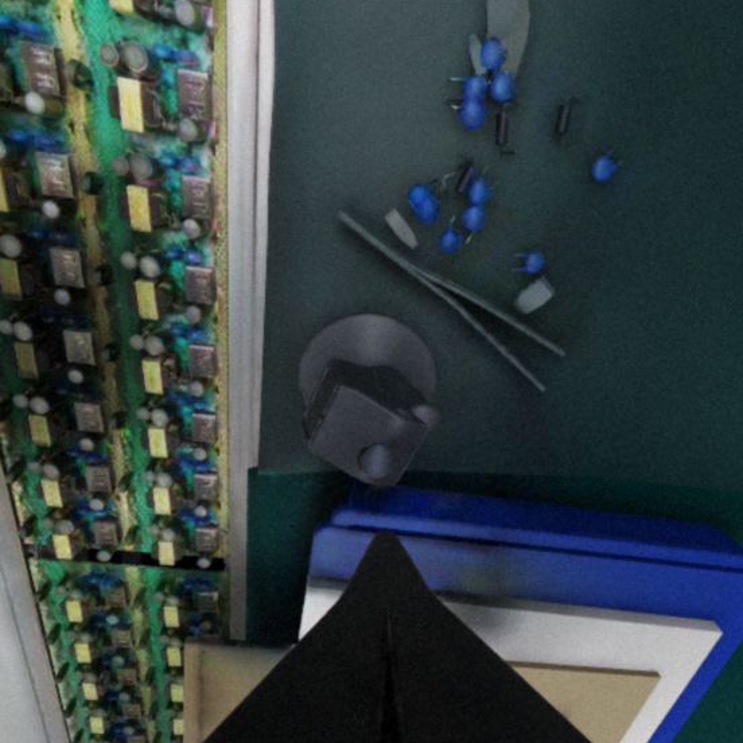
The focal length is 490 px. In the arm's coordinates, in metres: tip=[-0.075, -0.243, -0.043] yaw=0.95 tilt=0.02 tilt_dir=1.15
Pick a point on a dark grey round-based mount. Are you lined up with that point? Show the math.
Dark grey round-based mount: pixel (357, 391)
Spot straight below the gripper: (381, 465)
Error right in the image ~ -0.007 m
Error up in the image ~ 0.020 m
Image right, in the arm's axes = (cos(yaw), sin(yaw)) = (cos(0.95), sin(0.95)) = (0.582, 0.813)
Image up, in the arm's axes = (-sin(yaw), cos(yaw)) = (-0.813, 0.582)
Move = error right * image right + error up * image up = -0.007 * (0.582, 0.813) + 0.020 * (-0.813, 0.582) = (-0.020, 0.006) m
Target = tip + move = (-0.075, -0.243) + (-0.020, 0.006) = (-0.095, -0.237) m
Distance to move = sqrt((-0.020)**2 + 0.006**2) = 0.021 m
Lined up (within 0.02 m)? 0.021 >= 0.02, so no
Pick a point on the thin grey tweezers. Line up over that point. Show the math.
Thin grey tweezers: pixel (430, 276)
Spot straight below the gripper: (381, 465)
Error right in the image ~ 0.019 m
Error up in the image ~ 0.048 m
Image right, in the arm's axes = (cos(yaw), sin(yaw)) = (cos(0.95), sin(0.95)) = (0.582, 0.813)
Image up, in the arm's axes = (-sin(yaw), cos(yaw)) = (-0.813, 0.582)
Move = error right * image right + error up * image up = 0.019 * (0.582, 0.813) + 0.048 * (-0.813, 0.582) = (-0.028, 0.043) m
Target = tip + move = (-0.075, -0.243) + (-0.028, 0.043) = (-0.103, -0.200) m
Distance to move = sqrt((-0.028)**2 + 0.043**2) = 0.051 m
Lined up before the move (within 0.02 m)? 0.051 >= 0.02, so no
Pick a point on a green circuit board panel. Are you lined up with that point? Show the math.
Green circuit board panel: pixel (59, 144)
Spot straight below the gripper: (381, 465)
Error right in the image ~ -0.106 m
Error up in the image ~ 0.088 m
Image right, in the arm's axes = (cos(yaw), sin(yaw)) = (cos(0.95), sin(0.95)) = (0.582, 0.813)
Image up, in the arm's axes = (-sin(yaw), cos(yaw)) = (-0.813, 0.582)
Move = error right * image right + error up * image up = -0.106 * (0.582, 0.813) + 0.088 * (-0.813, 0.582) = (-0.133, -0.035) m
Target = tip + move = (-0.075, -0.243) + (-0.133, -0.035) = (-0.208, -0.278) m
Distance to move = sqrt((-0.133)**2 + (-0.035)**2) = 0.138 m
Lined up (within 0.02 m)? 0.138 >= 0.02, so no
